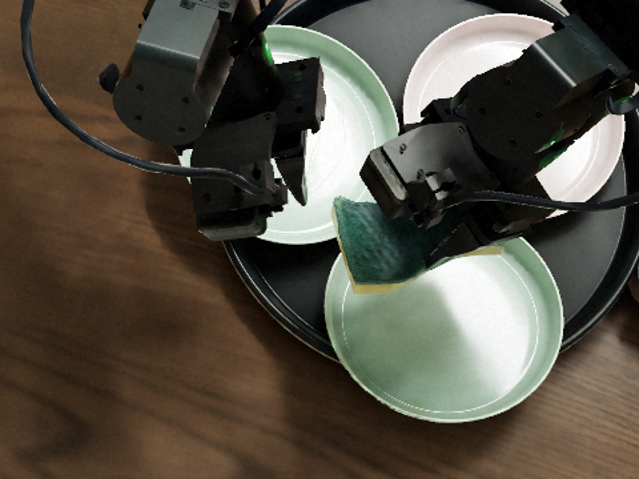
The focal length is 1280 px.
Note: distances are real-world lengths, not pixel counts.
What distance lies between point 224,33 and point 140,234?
296mm

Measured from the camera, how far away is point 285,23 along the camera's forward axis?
1.064 meters

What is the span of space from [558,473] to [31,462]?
0.401 meters

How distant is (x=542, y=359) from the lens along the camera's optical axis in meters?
0.977

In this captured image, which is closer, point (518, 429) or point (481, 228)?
point (481, 228)

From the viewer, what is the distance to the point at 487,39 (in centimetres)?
108.6

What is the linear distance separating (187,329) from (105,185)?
0.447 ft

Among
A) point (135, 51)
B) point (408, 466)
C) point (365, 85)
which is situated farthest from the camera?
point (365, 85)

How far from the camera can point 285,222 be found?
1013 mm

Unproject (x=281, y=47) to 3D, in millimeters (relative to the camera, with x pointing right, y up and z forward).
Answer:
(-31, 158, 1053)

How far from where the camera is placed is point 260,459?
97.1 centimetres

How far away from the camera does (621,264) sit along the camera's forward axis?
1.023 m

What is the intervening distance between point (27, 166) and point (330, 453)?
33.3 centimetres

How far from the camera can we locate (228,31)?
31.04 inches

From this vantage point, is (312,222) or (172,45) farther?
(312,222)

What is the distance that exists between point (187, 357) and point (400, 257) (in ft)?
0.650

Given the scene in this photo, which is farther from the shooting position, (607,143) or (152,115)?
(607,143)

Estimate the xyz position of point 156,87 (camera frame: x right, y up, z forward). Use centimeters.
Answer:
(-9.2, 8.6, 72.7)

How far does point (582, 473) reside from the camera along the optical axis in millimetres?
984

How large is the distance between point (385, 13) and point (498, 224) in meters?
0.318

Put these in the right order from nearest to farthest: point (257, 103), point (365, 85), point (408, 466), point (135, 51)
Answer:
point (135, 51), point (257, 103), point (408, 466), point (365, 85)

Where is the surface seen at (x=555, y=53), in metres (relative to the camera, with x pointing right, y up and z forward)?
(0.136, 0.107, 0.732)

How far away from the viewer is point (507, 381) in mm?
970
